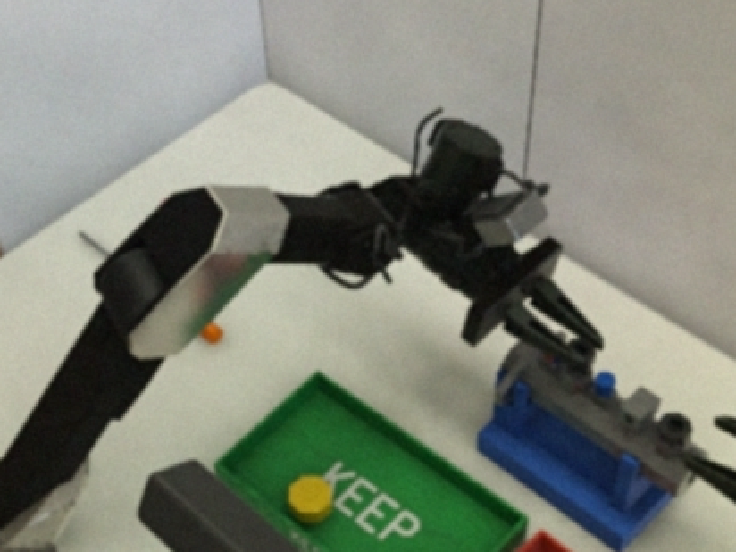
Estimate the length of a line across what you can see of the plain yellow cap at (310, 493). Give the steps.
Actual size ≈ 4.0 cm
Edge pixels: (310, 477), (310, 521)
Apparent size = 521 − 477 = 44 px
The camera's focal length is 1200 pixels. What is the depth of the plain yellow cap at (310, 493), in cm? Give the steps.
Distance = focal length × actual size / apparent size = 1200 × 4.0 / 44 = 109.1 cm
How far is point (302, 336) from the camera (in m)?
1.248
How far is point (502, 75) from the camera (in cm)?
119.4
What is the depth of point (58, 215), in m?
1.432
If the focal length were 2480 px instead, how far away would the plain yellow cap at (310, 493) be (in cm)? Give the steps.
Distance = focal length × actual size / apparent size = 2480 × 4.0 / 44 = 225.5 cm
